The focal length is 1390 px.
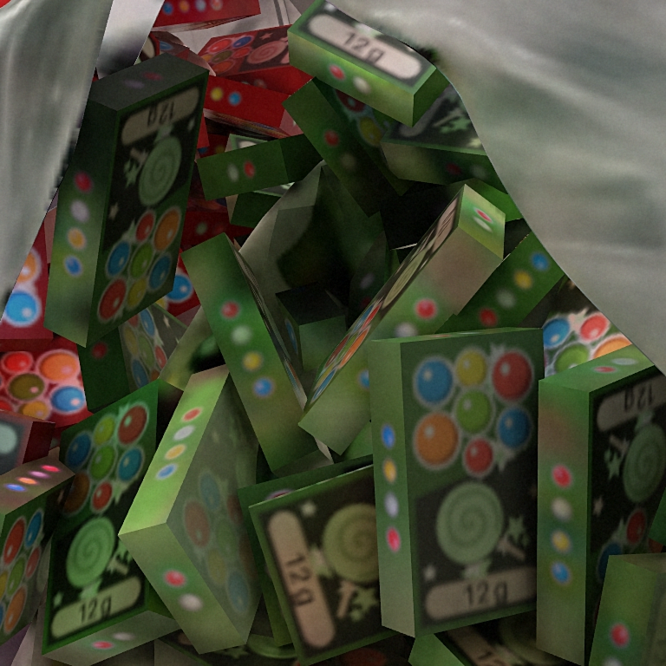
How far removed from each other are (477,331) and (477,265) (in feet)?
0.060

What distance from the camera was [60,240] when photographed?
394mm

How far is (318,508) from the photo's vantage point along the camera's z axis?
389 millimetres

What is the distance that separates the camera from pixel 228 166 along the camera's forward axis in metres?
0.491

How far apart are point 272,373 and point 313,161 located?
98 mm

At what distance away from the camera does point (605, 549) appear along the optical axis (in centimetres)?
36.2

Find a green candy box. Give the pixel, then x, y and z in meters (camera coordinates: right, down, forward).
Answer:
(107, 193), at (-0.062, -0.038, 0.381)

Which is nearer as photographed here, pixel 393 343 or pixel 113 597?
pixel 393 343

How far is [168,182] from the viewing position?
16.14 inches

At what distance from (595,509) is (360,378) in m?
0.078

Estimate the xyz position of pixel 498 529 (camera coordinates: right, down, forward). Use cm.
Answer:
(4.4, 5.2, 36.7)

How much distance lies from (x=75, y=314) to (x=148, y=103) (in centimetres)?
6.6

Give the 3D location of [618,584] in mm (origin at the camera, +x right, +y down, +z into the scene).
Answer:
(73, 64, 353)

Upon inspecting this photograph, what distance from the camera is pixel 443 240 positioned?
15.00 inches

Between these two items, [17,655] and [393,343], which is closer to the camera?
[393,343]

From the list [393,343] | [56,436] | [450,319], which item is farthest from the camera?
[56,436]

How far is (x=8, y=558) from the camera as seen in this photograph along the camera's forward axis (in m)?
0.394

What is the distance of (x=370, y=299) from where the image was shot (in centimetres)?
45.7
